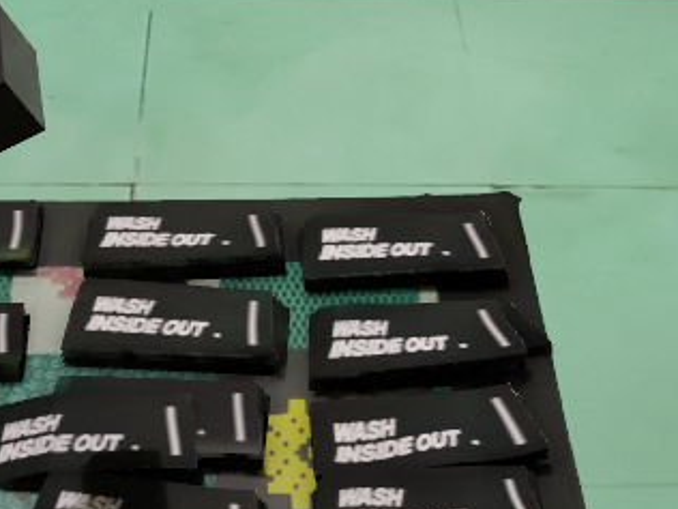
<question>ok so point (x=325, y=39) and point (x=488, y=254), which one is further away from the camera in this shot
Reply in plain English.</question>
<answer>Point (x=325, y=39) is more distant.</answer>
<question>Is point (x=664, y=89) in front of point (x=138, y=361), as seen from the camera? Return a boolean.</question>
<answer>False</answer>
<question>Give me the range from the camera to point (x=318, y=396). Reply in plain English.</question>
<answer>It's 51.2 cm away.</answer>
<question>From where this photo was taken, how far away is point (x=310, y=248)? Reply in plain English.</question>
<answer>About 56.2 cm from the camera.</answer>
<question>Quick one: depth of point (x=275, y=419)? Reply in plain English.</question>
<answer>Its depth is about 50.2 cm.</answer>
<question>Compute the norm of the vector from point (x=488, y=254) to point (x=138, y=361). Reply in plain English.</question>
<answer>The distance is about 17.4 cm.</answer>
